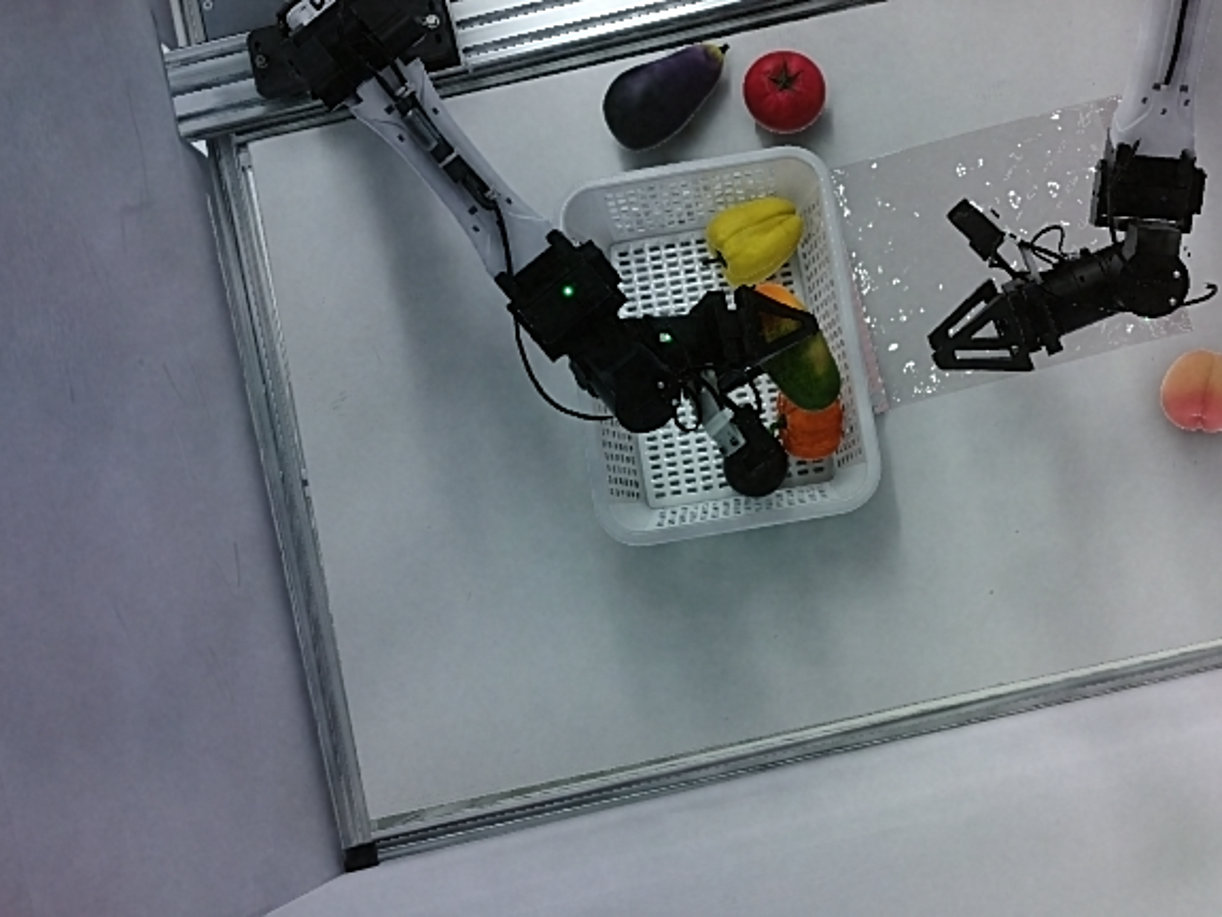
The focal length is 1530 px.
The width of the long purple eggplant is 0.2 ft.
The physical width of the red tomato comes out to 0.3 ft.
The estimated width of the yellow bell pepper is 0.3 ft.
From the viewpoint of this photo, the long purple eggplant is 4.9 ft away.
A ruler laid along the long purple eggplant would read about 0.4 ft.
